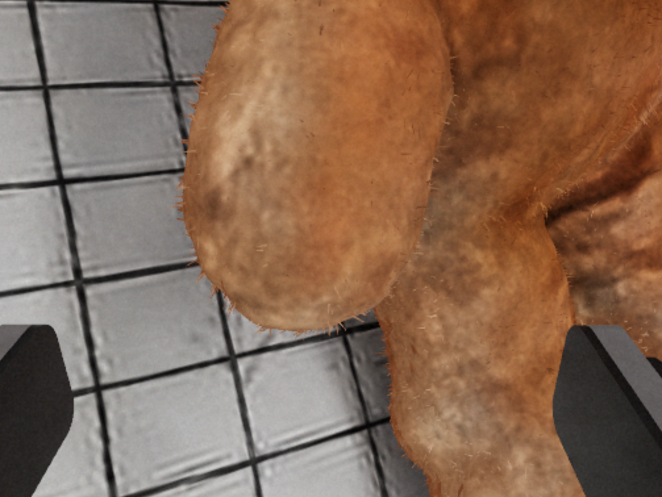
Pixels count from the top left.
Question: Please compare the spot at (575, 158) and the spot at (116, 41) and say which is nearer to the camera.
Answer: spot at (575, 158)

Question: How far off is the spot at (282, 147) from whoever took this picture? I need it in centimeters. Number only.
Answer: 12.7

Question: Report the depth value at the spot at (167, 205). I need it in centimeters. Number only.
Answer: 22.8

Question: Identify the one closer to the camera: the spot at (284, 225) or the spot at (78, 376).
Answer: spot at (284, 225)

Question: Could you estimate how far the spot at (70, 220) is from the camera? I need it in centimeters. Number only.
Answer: 21.4

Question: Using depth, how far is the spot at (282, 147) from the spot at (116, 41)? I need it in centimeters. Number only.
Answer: 15.0

